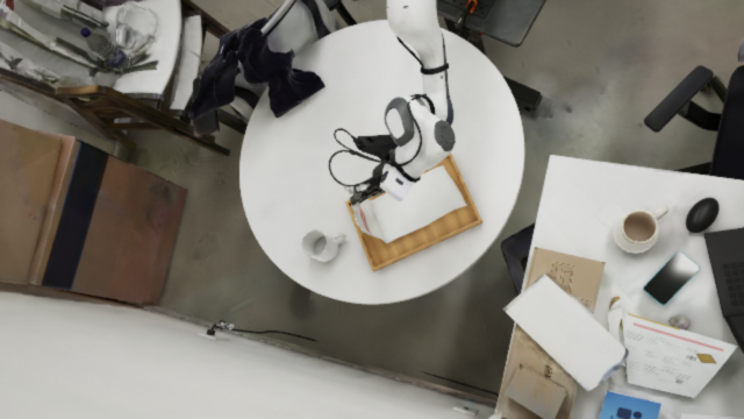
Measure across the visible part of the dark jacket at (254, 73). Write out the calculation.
True span ≈ 36.6 cm
Edge pixels: (189, 116), (291, 49)
Apparent span = √((291 - 189)² + (116 - 49)²) = 122 px
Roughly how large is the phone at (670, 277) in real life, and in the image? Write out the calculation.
True span ≈ 14.4 cm
Edge pixels: (651, 297), (690, 258)
Apparent span = √((690 - 651)² + (297 - 258)²) = 55 px
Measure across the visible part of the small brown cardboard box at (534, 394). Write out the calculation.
True span ≈ 8.6 cm
Edge pixels: (526, 408), (544, 378)
Apparent span = √((544 - 526)² + (408 - 378)²) = 35 px
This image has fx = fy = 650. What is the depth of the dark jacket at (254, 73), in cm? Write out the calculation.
Distance from the camera = focal length · true span / apparent span = 650 · 36.6 / 122 = 195.0 cm
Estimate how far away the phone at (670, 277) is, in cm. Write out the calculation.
Distance from the camera = focal length · true span / apparent span = 650 · 14.4 / 55 = 170.2 cm
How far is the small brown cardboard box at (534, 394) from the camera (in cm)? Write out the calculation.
Distance from the camera = focal length · true span / apparent span = 650 · 8.6 / 35 = 159.7 cm
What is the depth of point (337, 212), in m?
2.00
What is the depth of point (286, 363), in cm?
213.3
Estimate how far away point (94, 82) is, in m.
2.53
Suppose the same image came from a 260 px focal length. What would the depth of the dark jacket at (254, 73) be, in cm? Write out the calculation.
Distance from the camera = focal length · true span / apparent span = 260 · 36.6 / 122 = 78.0 cm
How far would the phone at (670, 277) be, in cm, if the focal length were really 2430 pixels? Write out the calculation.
Distance from the camera = focal length · true span / apparent span = 2430 · 14.4 / 55 = 636.2 cm
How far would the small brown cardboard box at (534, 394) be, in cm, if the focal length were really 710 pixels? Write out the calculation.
Distance from the camera = focal length · true span / apparent span = 710 · 8.6 / 35 = 174.5 cm
